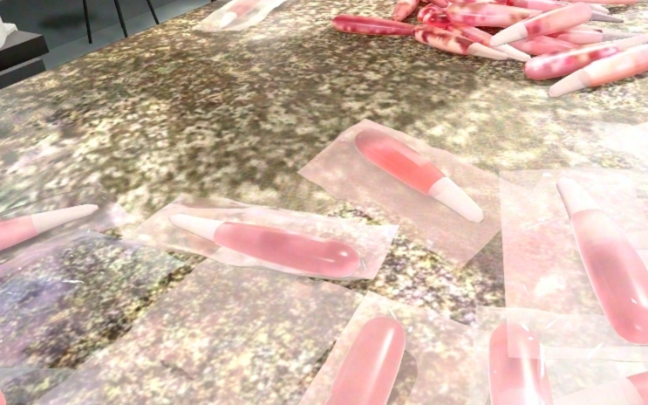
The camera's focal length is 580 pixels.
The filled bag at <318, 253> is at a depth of 24.1 cm.
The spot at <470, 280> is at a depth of 25.2 cm.
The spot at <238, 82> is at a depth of 46.2 cm.
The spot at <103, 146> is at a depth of 38.9 cm.
